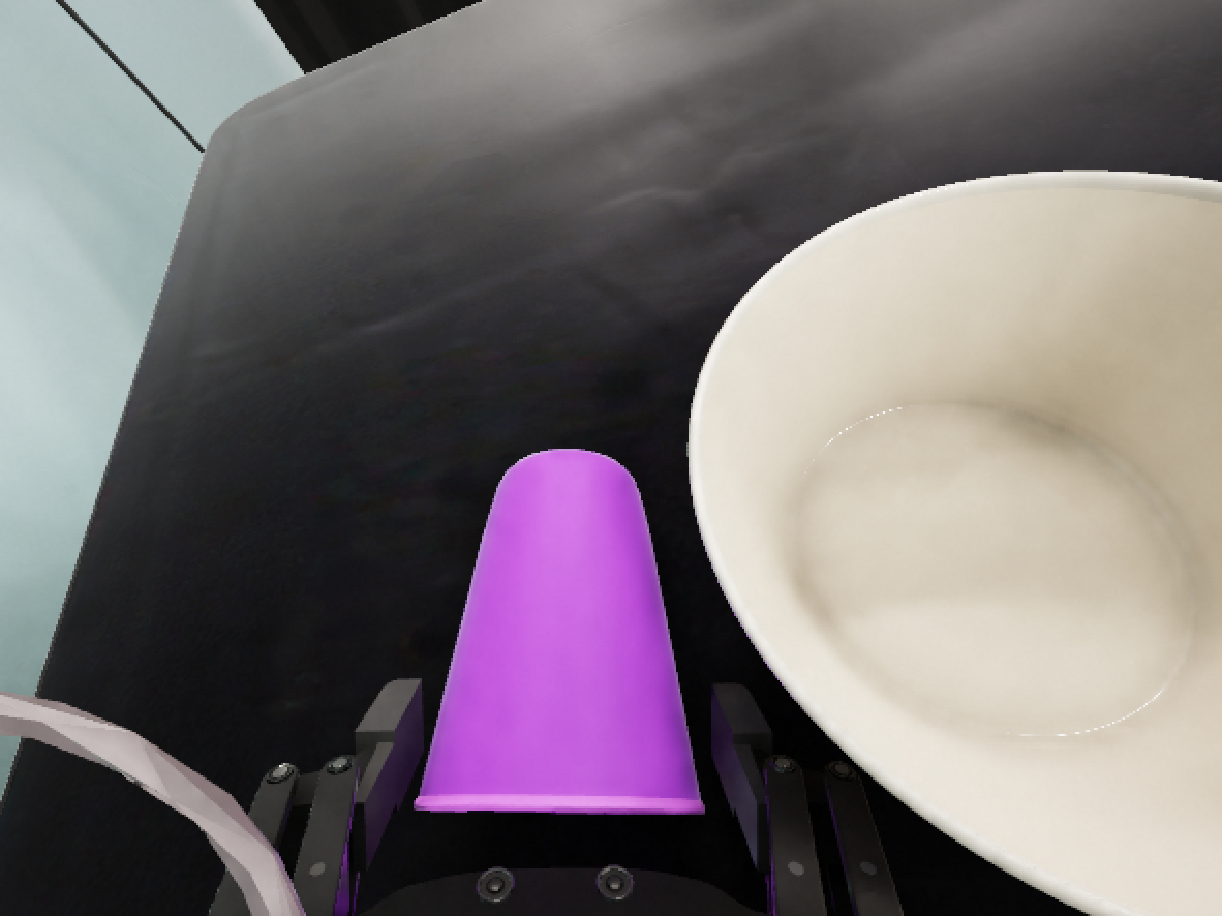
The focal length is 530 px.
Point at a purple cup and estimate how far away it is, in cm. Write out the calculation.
Pixel: (540, 642)
Endpoints: (559, 812), (564, 449)
Size in pixels = sqrt((564 - 559)**2 + (812 - 449)**2) = 363 px
Real size ~ 8.1 cm
Distance = focal length * real size / size in pixels = 530 * 8.1 / 363 = 11.8 cm
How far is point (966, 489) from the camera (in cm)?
14.8
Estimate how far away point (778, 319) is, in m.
0.13
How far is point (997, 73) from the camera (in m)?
0.24
